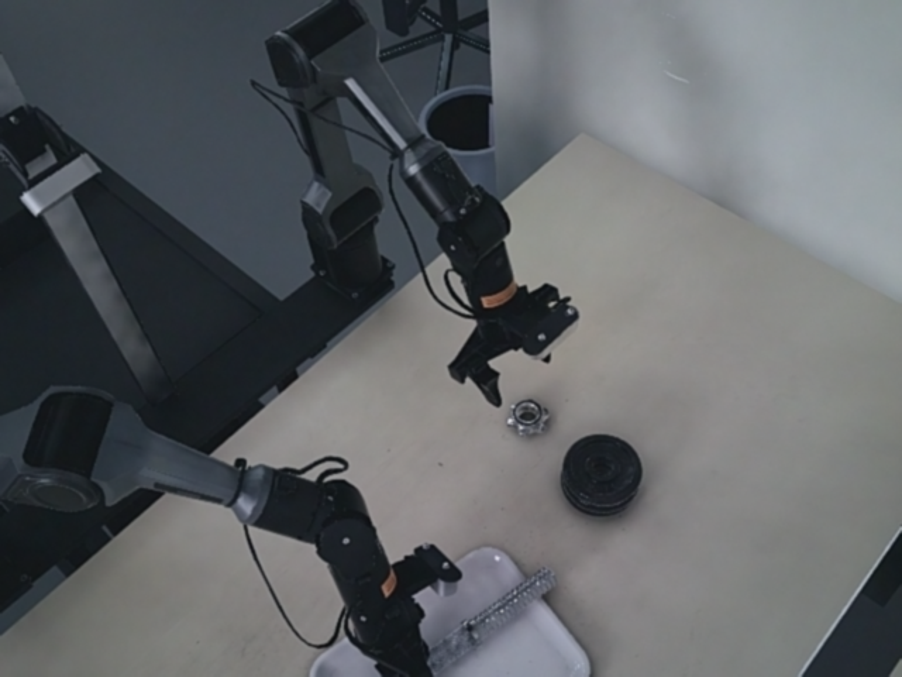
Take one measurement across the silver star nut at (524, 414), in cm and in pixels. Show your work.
Actual size ≈ 5.2 cm
Edge pixels: (512, 404), (543, 431)
Size in the image = √((543 - 512)² + (431 - 404)²) = 41 px
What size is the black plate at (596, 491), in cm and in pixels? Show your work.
Actual size ≈ 9.3 cm
Edge pixels: (562, 470), (642, 470)
Size in the image = 642 - 562 = 80 px
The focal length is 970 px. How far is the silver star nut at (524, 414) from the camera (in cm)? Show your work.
Depth = focal length · actual size / size in the image = 970 · 5.2 / 41 = 123.0 cm
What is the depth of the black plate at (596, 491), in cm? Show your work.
Depth = focal length · actual size / size in the image = 970 · 9.3 / 80 = 112.8 cm
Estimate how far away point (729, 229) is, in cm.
142.6
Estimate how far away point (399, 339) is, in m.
1.346
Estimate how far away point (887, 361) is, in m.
1.268
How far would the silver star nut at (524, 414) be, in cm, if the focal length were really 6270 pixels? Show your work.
Depth = focal length · actual size / size in the image = 6270 · 5.2 / 41 = 795.2 cm
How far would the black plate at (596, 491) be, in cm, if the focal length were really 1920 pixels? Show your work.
Depth = focal length · actual size / size in the image = 1920 · 9.3 / 80 = 223.2 cm
